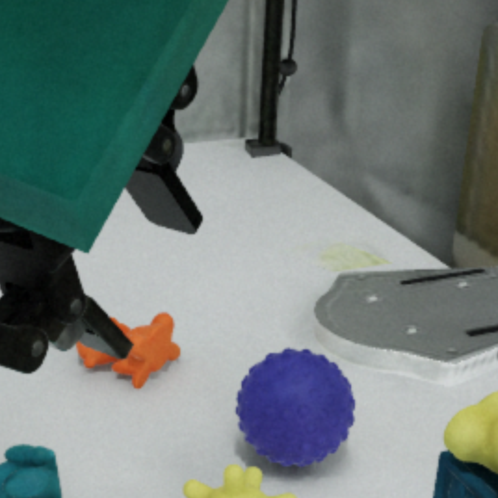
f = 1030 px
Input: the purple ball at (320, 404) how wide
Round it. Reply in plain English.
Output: The purple ball at (320, 404) is approximately 3 inches in width.
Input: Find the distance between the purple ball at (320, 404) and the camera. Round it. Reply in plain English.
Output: The purple ball at (320, 404) is at a depth of 28 inches.
